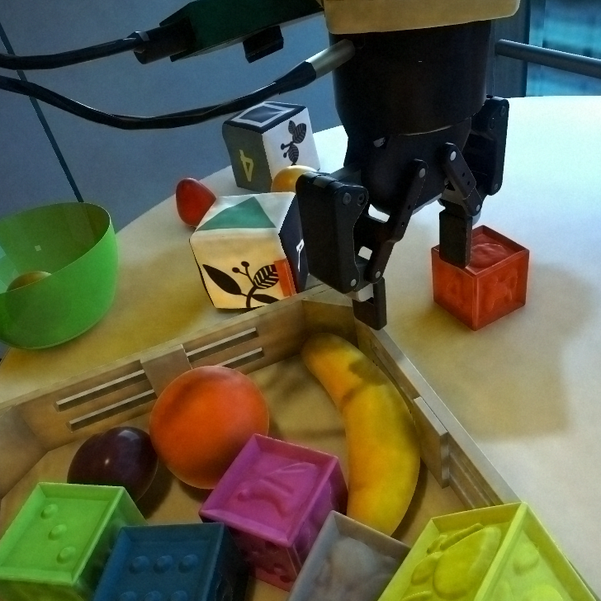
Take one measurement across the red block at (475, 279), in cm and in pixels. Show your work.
True size ≈ 8.5 cm
Opposite edges: (433, 298), (529, 255)
Size in the image = √((529 − 433)² + (298 − 255)²) = 105 px
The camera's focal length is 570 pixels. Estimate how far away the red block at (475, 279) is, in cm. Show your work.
Depth = focal length × true size ÷ size in the image = 570 × 8.5 ÷ 105 = 46.1 cm
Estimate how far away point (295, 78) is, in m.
0.225
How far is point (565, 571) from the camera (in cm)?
21.8
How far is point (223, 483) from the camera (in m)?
0.294
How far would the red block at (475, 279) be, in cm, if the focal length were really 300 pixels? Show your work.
Depth = focal length × true size ÷ size in the image = 300 × 8.5 ÷ 105 = 24.3 cm
